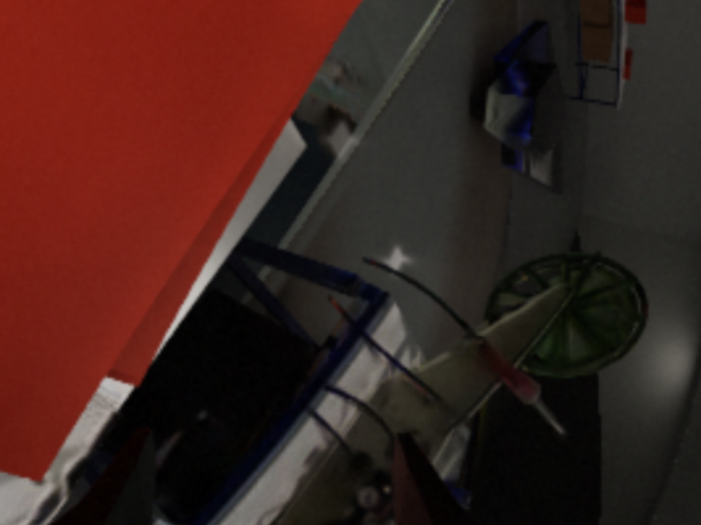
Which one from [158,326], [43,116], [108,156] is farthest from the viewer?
[158,326]

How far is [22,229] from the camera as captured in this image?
0.13 metres

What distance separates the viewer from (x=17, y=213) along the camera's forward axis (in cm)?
12.6

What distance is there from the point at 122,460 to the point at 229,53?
0.16 meters

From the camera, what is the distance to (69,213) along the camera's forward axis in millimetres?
142

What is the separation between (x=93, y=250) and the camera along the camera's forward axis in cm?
15.4

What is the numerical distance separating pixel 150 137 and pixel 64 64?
0.04 meters

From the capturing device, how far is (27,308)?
138 millimetres

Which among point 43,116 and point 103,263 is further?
point 103,263

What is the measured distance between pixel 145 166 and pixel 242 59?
0.06m

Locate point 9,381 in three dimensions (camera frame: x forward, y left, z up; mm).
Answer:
(138, 119, -48)

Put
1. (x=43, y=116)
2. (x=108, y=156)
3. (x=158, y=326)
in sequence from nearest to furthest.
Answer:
(x=43, y=116) → (x=108, y=156) → (x=158, y=326)

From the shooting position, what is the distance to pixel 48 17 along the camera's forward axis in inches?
4.40

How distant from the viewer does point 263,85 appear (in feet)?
0.65

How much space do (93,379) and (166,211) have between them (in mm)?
76

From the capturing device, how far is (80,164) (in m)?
0.14

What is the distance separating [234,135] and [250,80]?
25mm

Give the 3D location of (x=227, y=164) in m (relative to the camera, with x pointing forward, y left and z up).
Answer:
(0.196, 0.052, 0.042)

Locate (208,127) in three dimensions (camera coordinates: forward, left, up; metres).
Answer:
(0.181, 0.057, 0.054)

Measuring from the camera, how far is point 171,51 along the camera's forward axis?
15.5 cm

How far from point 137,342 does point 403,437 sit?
0.434ft
